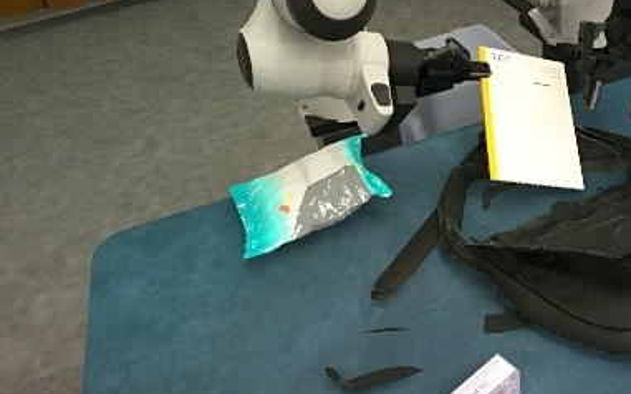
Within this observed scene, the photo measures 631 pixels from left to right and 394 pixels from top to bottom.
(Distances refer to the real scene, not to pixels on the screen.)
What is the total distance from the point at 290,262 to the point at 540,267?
33.5 cm

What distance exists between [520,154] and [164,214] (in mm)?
1707

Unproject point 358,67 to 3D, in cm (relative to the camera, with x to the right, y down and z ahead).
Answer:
(5.4, -16.1, 77.5)

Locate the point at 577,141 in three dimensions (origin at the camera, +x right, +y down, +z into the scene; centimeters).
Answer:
(38.9, -8.2, 89.9)

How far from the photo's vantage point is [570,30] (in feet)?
3.697

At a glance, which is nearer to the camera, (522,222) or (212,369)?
(212,369)

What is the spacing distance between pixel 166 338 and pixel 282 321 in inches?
5.79

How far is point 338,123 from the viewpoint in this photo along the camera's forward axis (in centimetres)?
110.4

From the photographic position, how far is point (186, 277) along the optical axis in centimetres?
90.2

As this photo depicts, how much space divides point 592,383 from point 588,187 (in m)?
0.321

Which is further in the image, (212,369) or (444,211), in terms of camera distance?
(444,211)

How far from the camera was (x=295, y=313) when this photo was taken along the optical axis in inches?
31.66

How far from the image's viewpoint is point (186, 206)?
7.706 ft

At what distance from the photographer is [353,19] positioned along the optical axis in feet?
2.203

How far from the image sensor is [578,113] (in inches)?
39.28

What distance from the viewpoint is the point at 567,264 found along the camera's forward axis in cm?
72.2

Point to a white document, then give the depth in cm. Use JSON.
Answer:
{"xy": [512, 128], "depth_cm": 85.3}

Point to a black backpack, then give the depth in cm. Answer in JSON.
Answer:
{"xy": [626, 290], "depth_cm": 66.4}

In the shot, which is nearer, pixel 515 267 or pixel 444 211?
pixel 515 267
